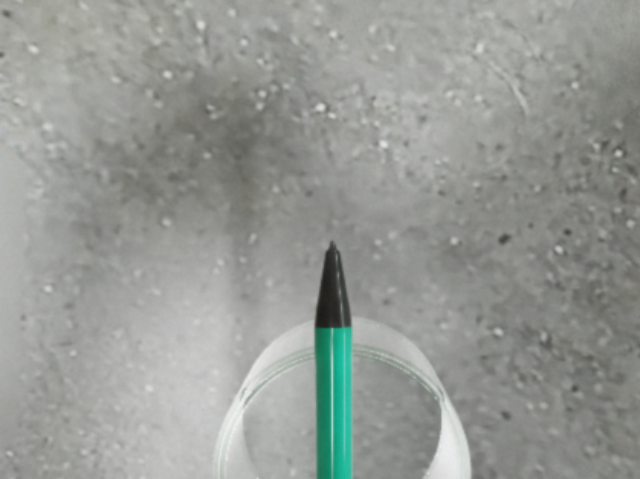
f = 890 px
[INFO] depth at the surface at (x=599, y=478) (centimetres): 34.1
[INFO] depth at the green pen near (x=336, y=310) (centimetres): 24.5
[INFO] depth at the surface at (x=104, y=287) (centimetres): 34.8
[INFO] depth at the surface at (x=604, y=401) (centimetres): 34.1
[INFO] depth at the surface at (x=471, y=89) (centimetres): 34.6
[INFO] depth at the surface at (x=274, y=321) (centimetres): 34.6
